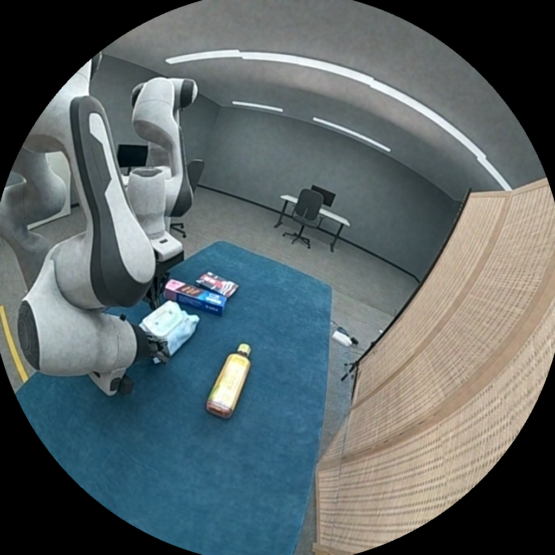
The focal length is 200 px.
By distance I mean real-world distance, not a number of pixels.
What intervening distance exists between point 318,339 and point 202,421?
1.616ft

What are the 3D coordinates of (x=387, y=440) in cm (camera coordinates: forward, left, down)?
(47.1, -40.3, 60.0)

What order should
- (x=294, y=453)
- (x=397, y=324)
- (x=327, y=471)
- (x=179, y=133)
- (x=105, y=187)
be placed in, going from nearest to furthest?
(x=105, y=187), (x=294, y=453), (x=179, y=133), (x=327, y=471), (x=397, y=324)

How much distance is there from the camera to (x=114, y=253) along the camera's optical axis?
13.8cm

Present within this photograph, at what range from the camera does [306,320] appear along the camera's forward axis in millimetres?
777

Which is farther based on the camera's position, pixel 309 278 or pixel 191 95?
pixel 309 278

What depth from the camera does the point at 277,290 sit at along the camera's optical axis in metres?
0.888

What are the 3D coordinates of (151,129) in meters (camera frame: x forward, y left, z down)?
(0.314, 0.304, -0.356)

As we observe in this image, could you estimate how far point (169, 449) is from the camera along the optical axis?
250 millimetres

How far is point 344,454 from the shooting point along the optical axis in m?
0.641

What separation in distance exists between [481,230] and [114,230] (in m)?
1.299

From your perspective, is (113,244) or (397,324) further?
(397,324)

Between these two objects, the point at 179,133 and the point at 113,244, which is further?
the point at 179,133

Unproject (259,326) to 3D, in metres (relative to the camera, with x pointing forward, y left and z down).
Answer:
(0.665, 0.061, 0.167)

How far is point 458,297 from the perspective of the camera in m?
0.663

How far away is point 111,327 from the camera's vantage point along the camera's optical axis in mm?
195

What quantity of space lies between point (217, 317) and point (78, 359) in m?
0.512

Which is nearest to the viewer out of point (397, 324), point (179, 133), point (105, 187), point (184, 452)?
point (105, 187)

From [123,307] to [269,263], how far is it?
0.947m

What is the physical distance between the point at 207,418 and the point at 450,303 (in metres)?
1.106

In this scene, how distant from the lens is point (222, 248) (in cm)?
105.8

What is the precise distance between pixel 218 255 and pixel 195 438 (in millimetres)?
829

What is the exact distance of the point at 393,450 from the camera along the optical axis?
42.1 centimetres
